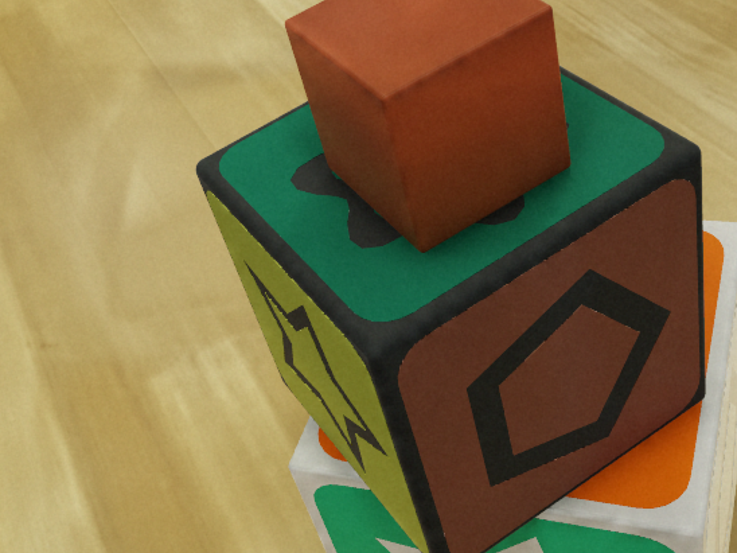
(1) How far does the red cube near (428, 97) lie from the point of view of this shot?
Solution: Around 12.8 cm
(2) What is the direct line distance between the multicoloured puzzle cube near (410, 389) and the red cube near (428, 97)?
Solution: Around 3.7 cm
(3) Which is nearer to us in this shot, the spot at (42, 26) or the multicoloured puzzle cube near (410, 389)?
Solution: The multicoloured puzzle cube near (410, 389)
